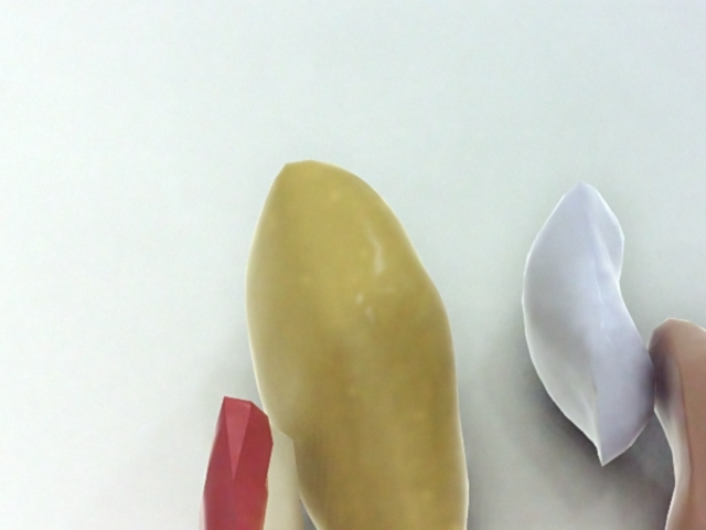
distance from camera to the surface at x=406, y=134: 60.5 centimeters
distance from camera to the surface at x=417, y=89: 61.2 centimeters
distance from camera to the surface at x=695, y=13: 61.7 centimeters
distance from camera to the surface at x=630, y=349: 51.3 centimeters
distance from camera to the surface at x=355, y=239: 49.1 centimeters
